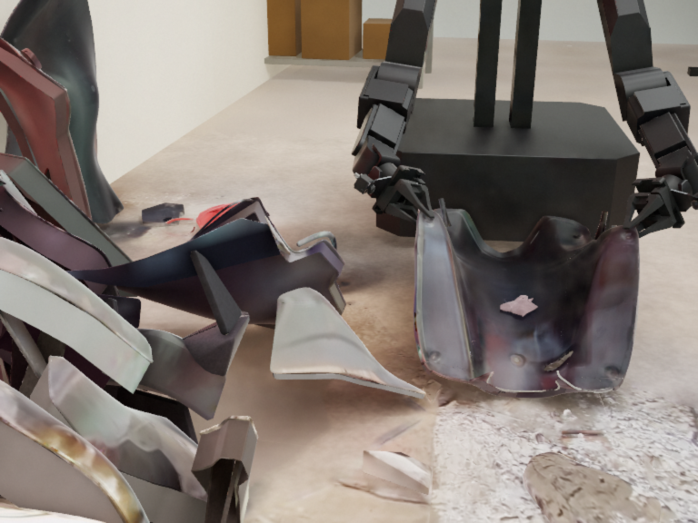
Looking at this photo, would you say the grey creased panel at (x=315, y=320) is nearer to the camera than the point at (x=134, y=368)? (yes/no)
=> No
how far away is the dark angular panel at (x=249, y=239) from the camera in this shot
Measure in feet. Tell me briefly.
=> It's about 4.0 ft away.
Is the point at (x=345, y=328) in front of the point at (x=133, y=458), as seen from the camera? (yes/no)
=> No
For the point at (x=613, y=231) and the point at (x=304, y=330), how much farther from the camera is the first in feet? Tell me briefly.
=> By about 0.7 ft.
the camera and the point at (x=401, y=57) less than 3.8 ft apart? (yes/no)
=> No
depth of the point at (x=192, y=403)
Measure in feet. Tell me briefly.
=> About 3.8 ft from the camera.
